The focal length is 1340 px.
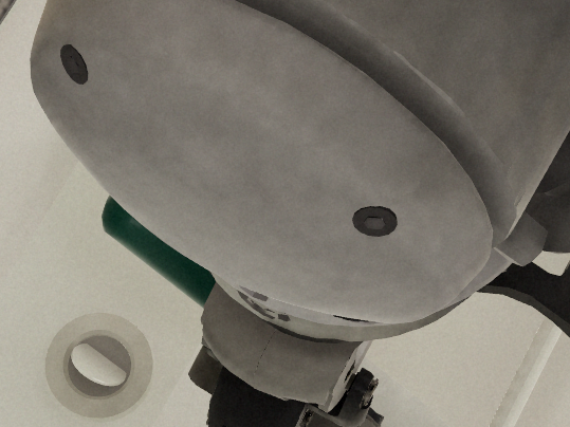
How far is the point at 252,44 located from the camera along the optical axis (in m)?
0.159

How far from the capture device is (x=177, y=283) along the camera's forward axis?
1.326ft

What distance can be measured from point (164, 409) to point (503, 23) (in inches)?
20.36

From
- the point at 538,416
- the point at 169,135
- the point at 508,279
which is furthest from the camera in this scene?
the point at 538,416

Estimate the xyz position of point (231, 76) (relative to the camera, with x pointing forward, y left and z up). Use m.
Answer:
(0.159, 0.006, 0.016)

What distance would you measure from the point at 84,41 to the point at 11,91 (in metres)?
0.431

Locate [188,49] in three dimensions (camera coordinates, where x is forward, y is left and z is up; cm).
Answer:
(16.1, 1.2, 2.0)

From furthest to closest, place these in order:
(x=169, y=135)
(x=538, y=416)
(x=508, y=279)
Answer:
(x=538, y=416) > (x=508, y=279) > (x=169, y=135)

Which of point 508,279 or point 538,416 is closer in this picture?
point 508,279

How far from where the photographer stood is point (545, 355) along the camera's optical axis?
1.714 ft

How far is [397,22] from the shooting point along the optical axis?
0.162 m

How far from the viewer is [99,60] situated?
0.169 metres

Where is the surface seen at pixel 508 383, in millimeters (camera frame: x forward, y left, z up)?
(670, -111, -85)

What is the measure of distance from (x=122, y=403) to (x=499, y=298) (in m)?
0.199

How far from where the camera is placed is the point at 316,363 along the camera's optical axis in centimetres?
31.9

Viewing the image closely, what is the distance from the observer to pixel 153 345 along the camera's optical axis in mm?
673

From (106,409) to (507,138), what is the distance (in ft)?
1.660

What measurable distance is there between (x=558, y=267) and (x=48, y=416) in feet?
0.887

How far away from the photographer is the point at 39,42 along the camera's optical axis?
0.594 ft

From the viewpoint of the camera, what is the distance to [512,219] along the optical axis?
7.34 inches

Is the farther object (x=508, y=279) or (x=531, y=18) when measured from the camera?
(x=508, y=279)

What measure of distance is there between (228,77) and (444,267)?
0.040 metres
